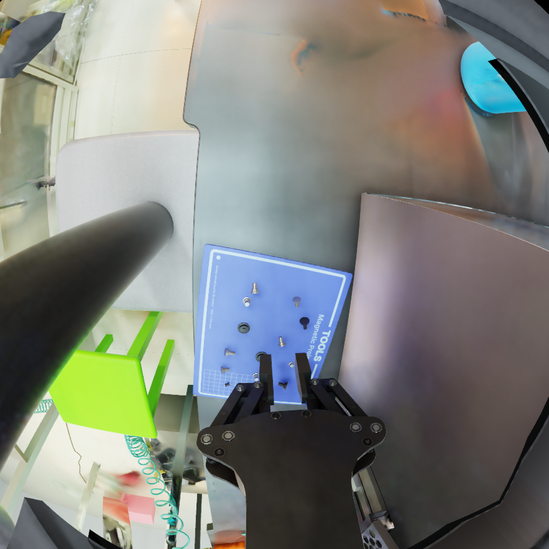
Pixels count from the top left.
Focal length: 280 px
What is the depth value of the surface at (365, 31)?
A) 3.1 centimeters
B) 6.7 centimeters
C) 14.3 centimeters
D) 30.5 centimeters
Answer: C
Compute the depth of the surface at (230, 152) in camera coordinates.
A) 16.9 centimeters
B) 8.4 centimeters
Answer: A
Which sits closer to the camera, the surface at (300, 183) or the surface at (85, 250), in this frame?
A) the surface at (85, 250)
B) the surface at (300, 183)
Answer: B
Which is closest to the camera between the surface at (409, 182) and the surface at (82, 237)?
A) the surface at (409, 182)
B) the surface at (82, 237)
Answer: A
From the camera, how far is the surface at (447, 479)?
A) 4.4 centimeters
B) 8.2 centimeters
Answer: B
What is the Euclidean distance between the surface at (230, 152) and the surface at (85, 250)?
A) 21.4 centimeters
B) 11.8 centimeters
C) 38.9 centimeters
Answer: A
